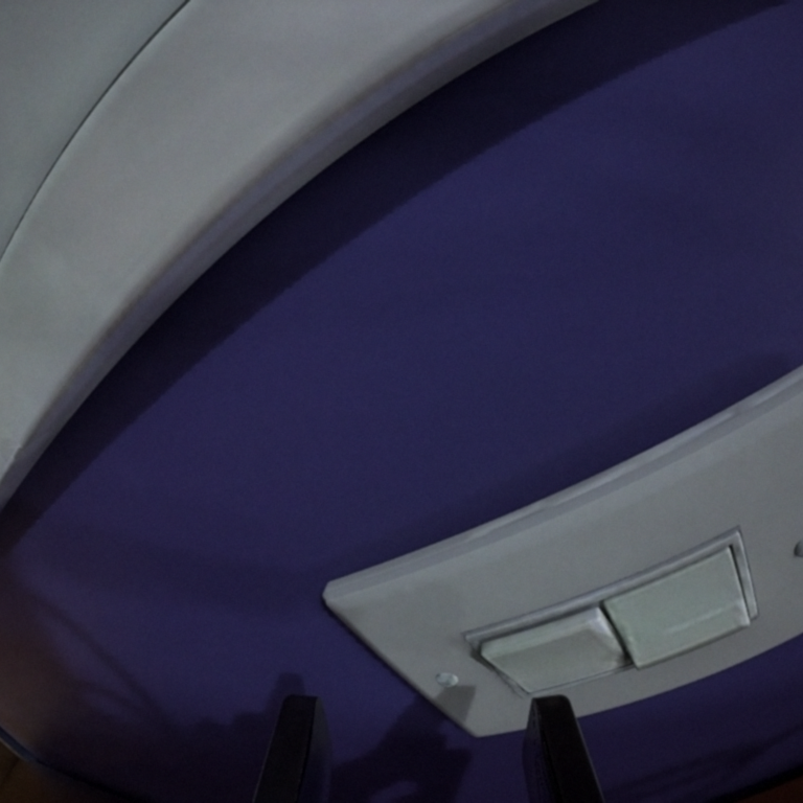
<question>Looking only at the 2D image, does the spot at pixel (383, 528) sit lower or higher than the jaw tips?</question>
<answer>higher</answer>
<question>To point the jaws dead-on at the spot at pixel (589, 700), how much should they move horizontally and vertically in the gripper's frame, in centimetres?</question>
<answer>right by 4.7 cm, down by 2.7 cm</answer>
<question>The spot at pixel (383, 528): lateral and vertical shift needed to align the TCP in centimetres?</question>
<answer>left by 1.0 cm, up by 2.7 cm</answer>
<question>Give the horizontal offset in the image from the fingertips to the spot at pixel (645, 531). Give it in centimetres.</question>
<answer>right by 4.3 cm</answer>
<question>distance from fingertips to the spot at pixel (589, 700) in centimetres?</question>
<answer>6.0 cm</answer>
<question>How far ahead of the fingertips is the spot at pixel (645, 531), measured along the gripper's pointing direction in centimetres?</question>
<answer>1.3 cm</answer>
